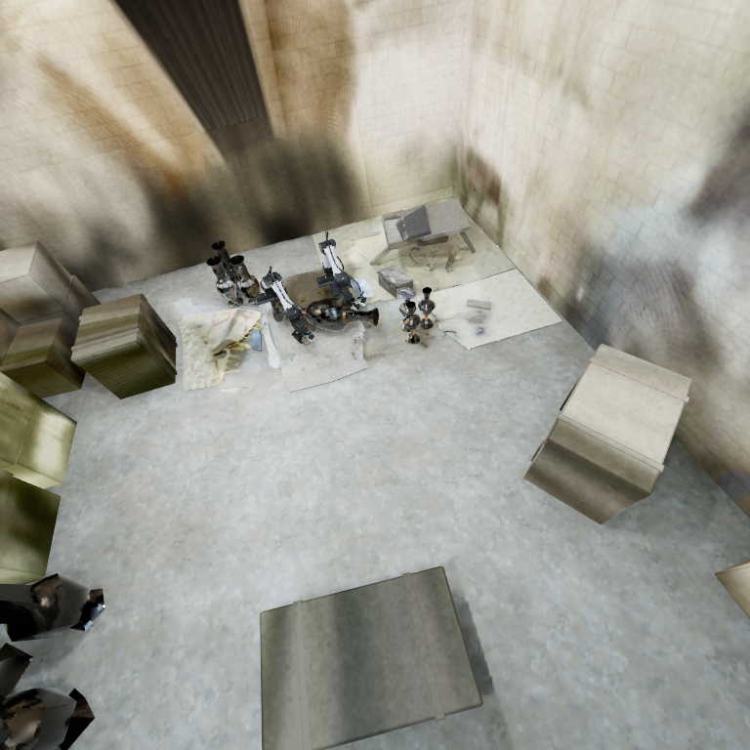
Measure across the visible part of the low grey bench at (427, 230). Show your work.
True span ≈ 61.6 cm
Endpoints: (385, 236), (469, 225)
Span in pixels = √((469 − 385)² + (236 − 225)²) = 85 px
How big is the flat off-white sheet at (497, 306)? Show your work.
True span ≈ 76.9 cm
Endpoints: (437, 324), (539, 295)
Span in pixels = √((539 − 437)² + (324 − 295)²) = 106 px
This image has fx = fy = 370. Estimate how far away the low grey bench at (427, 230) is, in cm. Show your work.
Distance = focal length × true span ÷ span in pixels = 370 × 61.6 ÷ 85 = 268.1 cm
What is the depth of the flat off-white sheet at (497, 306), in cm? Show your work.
Distance = focal length × true span ÷ span in pixels = 370 × 76.9 ÷ 106 = 268.4 cm
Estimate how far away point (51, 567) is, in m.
1.805
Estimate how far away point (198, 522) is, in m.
1.870
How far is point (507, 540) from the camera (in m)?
1.691
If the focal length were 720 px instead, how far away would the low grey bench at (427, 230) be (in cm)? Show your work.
Distance = focal length × true span ÷ span in pixels = 720 × 61.6 ÷ 85 = 521.8 cm
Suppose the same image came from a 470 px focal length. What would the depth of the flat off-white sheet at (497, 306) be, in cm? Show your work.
Distance = focal length × true span ÷ span in pixels = 470 × 76.9 ÷ 106 = 341.0 cm
